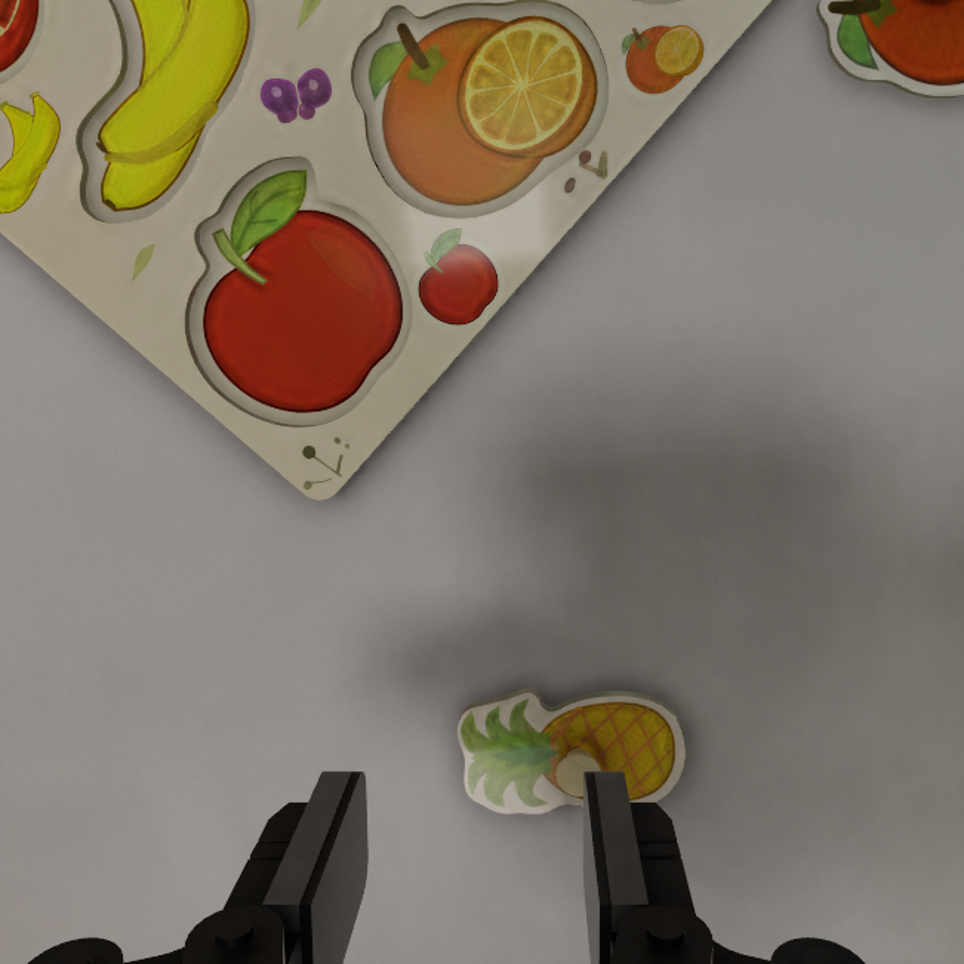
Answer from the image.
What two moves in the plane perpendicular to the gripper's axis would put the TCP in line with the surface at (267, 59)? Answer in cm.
left: 6.3 cm / up: 14.8 cm

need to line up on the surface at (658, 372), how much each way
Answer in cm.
right: 4.5 cm / up: 6.2 cm

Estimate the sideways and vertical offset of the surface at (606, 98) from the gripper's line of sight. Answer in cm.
right: 2.9 cm / up: 13.8 cm

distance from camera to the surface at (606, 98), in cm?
26.8 cm

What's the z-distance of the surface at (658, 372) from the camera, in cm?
28.1 cm

